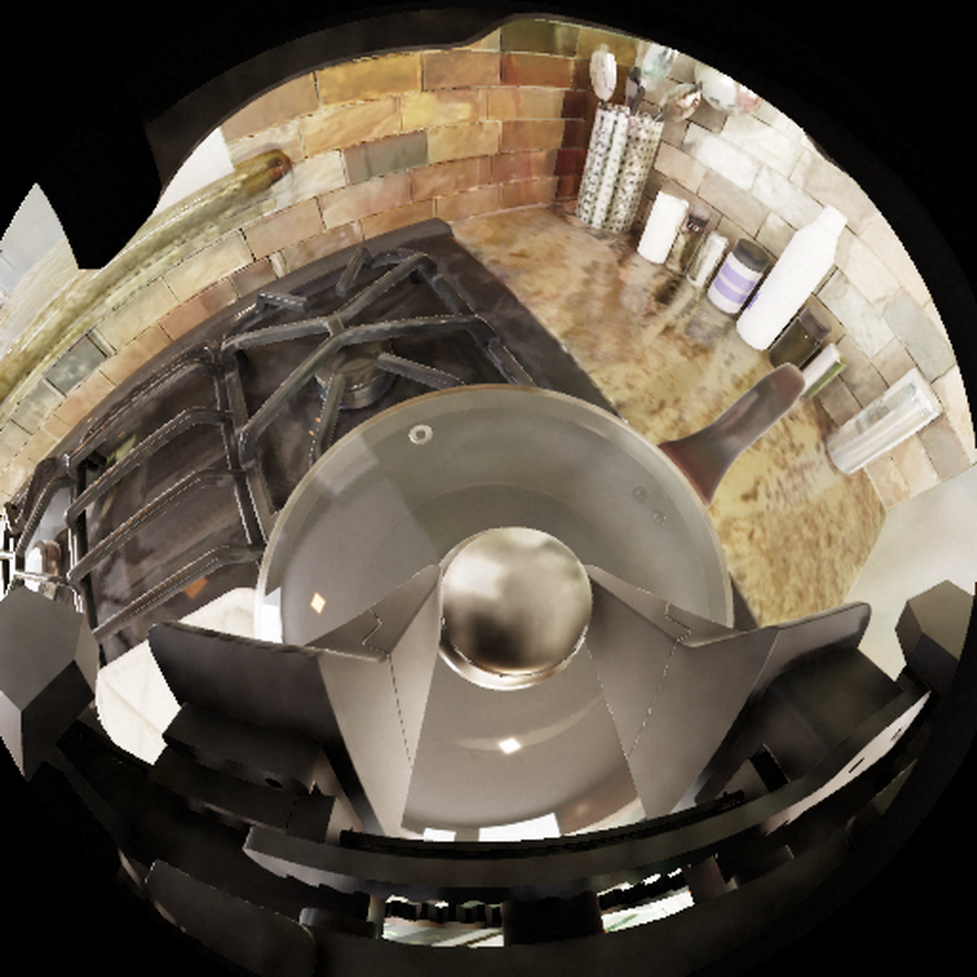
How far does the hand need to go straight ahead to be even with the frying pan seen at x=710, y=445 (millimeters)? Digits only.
70
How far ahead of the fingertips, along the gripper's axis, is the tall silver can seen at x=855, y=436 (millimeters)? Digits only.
158
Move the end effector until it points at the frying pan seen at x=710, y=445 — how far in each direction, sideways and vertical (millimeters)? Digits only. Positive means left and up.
-114, +31
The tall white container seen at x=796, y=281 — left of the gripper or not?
no
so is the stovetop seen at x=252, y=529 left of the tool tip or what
yes
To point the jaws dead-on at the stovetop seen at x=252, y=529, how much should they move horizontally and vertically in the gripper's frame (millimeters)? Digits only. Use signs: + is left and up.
+156, -28
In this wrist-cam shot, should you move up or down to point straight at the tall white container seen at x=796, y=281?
up
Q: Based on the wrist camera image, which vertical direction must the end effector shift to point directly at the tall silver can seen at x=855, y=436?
up
